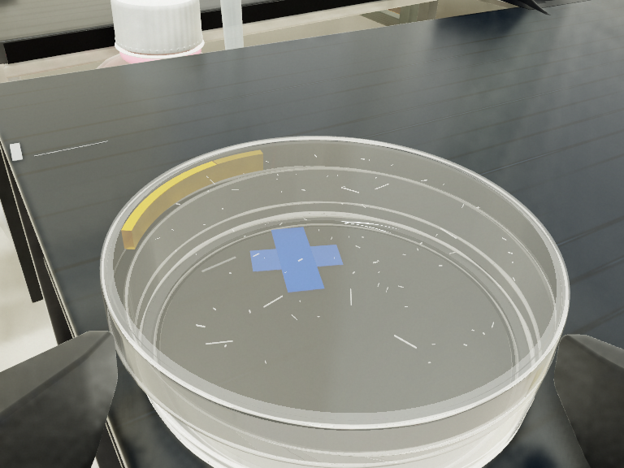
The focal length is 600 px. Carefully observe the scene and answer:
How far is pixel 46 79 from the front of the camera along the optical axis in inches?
9.50

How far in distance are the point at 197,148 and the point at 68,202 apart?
0.047 meters

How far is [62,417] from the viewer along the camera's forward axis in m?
0.084

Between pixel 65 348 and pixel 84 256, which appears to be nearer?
pixel 65 348

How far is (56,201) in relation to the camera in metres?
0.170

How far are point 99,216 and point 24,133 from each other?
0.061 meters

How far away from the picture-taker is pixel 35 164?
0.611 ft

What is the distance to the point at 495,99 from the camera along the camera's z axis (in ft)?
0.803

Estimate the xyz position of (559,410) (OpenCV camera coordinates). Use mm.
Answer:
(49, 35, 118)

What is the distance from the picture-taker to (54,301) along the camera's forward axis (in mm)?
282

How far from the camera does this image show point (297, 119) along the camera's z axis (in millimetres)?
221

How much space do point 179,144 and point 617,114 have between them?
171 millimetres

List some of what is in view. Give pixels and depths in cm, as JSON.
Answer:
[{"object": "petri dish lid", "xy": [413, 301], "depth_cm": 10.9}]

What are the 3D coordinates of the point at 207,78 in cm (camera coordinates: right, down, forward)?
(-4.4, -6.5, 25.0)

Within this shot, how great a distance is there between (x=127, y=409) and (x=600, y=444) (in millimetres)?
83

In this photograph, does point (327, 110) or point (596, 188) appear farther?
point (327, 110)

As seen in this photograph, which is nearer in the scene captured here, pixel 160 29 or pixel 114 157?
pixel 114 157

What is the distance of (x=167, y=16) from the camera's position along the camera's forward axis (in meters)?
0.266
